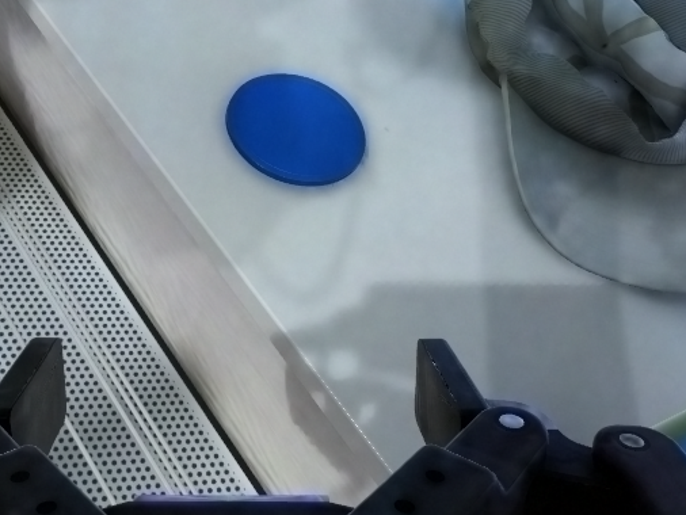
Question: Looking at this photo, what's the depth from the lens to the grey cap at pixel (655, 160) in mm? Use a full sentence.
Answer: The distance between the lens and the grey cap at pixel (655, 160) is 424mm.

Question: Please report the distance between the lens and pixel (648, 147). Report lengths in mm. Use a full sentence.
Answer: The range from the camera to pixel (648, 147) is 410mm.

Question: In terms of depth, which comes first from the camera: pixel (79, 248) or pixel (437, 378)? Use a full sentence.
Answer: Between pixel (79, 248) and pixel (437, 378), the one more in the foreground is pixel (437, 378).

